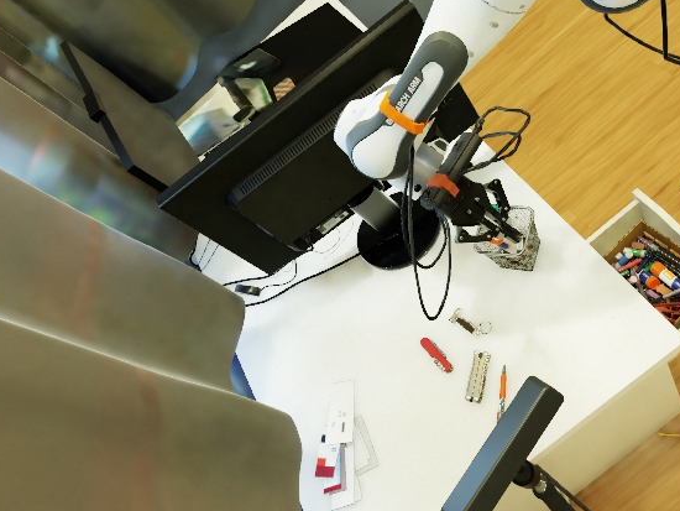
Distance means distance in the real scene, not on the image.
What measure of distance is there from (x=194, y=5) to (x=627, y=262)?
4.398ft

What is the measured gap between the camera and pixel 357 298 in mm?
1355

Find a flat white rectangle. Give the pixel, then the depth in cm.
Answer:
(345, 433), 122.0 cm

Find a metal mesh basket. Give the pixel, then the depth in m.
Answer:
(532, 244), 1.125 m

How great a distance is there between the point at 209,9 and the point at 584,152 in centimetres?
125.2

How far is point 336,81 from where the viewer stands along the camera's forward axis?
3.465 feet

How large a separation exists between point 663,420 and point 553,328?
675 millimetres

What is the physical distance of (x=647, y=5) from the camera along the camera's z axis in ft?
6.971

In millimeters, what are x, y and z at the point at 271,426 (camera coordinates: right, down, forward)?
(-109, 284, 1049)

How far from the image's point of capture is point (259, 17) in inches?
77.85

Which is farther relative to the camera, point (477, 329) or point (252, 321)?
point (252, 321)

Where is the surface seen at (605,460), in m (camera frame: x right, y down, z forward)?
(0.674, 0.520, 1.514)

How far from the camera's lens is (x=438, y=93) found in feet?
2.558

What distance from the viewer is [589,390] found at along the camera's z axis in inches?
40.02

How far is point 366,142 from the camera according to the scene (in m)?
0.865

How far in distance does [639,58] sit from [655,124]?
287mm

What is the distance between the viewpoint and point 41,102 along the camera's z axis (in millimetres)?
1421

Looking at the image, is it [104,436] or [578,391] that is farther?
[578,391]

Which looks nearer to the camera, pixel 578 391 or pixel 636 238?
pixel 578 391
